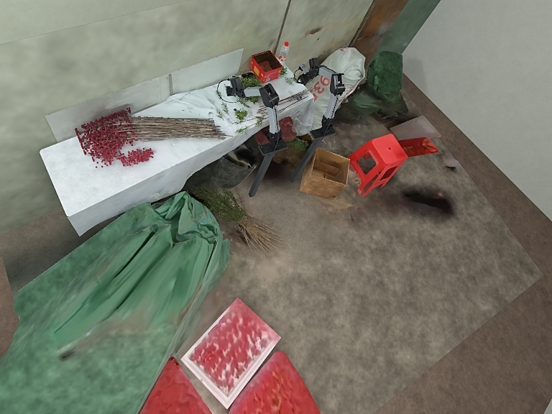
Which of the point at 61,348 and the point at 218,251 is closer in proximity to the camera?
the point at 61,348

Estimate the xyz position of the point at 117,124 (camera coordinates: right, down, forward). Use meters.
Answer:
(-0.993, -0.515, 2.138)

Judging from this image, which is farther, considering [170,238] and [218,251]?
[218,251]

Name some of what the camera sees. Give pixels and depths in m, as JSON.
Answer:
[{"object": "green tarp", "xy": [116, 345], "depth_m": 1.986}, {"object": "brown cardboard box", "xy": [320, 180], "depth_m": 3.084}, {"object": "red open tin box", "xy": [274, 74], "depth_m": 2.721}, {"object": "red plastic stool", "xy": [378, 146], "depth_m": 3.200}, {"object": "white board", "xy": [173, 85], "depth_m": 2.343}]

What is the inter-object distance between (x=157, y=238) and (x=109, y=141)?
0.659 metres

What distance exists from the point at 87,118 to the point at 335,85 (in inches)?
63.24

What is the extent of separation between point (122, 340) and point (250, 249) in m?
1.200

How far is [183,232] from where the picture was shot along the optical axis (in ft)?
7.382

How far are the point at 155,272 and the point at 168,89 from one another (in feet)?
4.056

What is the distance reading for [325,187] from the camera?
3.176m

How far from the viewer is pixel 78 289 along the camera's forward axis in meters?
1.995

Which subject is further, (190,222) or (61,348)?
(190,222)

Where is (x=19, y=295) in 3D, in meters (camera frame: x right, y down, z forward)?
(-1.614, 0.558, 2.145)

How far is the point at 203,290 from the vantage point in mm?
2454

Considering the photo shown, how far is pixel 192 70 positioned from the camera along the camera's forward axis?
235.1cm

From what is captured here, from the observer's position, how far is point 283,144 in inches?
98.40

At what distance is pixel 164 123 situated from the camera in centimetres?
223.8

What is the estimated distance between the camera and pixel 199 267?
2.236 metres
